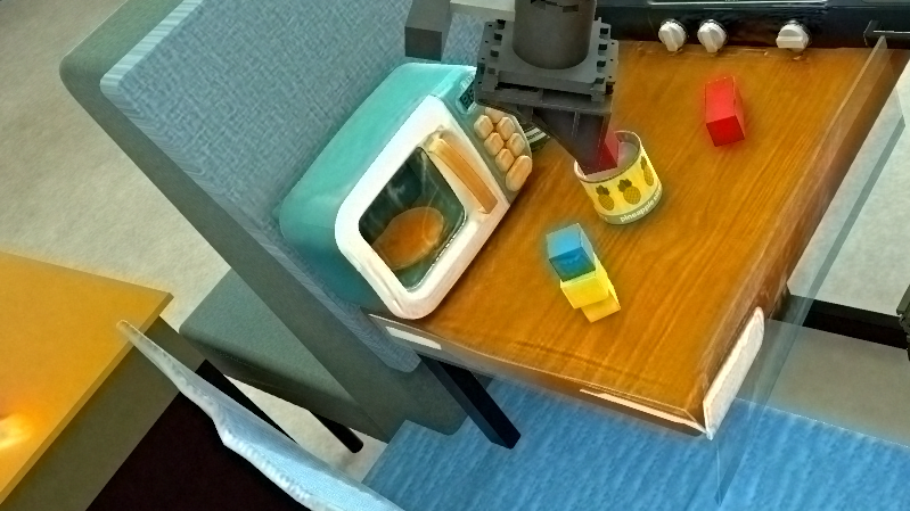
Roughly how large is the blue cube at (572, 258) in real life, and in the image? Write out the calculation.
Real size ≈ 4.0 cm
Endpoints: (561, 229), (579, 276)
Size in pixels = √((579 − 561)² + (276 − 229)²) = 50 px
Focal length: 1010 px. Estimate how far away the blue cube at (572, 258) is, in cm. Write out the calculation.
Distance from the camera = focal length × real size / size in pixels = 1010 × 4.0 / 50 = 80.8 cm
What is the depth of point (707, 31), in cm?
101.3
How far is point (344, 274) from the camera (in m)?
0.893
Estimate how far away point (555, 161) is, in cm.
102.1
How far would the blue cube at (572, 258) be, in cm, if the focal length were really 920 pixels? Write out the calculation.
Distance from the camera = focal length × real size / size in pixels = 920 × 4.0 / 50 = 73.6 cm
